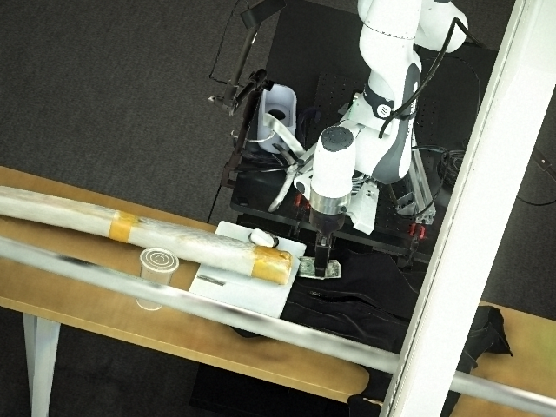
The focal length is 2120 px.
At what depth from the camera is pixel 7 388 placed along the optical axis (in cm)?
518.5

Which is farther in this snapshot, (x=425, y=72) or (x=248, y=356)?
(x=425, y=72)

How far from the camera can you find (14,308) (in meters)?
4.35

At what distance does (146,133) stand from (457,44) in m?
1.71

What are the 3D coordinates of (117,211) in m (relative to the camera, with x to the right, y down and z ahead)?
(-0.343, 0.007, 4.535)

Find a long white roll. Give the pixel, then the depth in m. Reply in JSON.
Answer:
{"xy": [53, 208], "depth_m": 4.506}

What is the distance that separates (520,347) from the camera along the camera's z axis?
15.092 feet

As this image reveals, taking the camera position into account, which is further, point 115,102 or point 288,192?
point 115,102

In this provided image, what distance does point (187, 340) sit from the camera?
436.1cm

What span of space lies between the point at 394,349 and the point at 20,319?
1.32 meters

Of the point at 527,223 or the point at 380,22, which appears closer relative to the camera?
the point at 380,22

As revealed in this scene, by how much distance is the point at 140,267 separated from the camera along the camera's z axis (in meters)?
4.53

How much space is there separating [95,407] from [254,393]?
1.287 feet

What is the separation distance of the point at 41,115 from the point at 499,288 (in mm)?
1427

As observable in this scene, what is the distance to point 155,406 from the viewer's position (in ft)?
17.25

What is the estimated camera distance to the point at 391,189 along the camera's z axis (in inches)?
177.24

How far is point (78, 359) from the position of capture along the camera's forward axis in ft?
17.51

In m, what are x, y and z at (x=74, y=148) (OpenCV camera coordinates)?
(-0.587, -0.172, 6.107)
